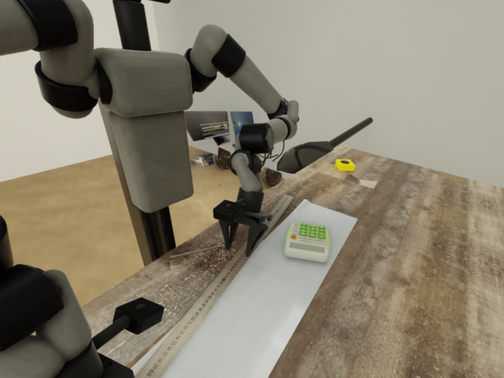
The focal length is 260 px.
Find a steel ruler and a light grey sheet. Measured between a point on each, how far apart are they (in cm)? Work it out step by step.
Steel ruler: pixel (167, 354), depth ≈ 41.0 cm
Light grey sheet: pixel (248, 310), depth ≈ 49.4 cm
Difference in the image plane ≈ 12.2 cm
Depth difference = 49.4 - 41.0 = 8.4 cm
Distance = sqrt(difference in the image plane^2 + depth difference^2) = sqrt(12.2^2 + 8.4^2) = 14.8 cm
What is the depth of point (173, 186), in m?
0.769
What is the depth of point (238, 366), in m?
0.407
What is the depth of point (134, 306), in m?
0.328
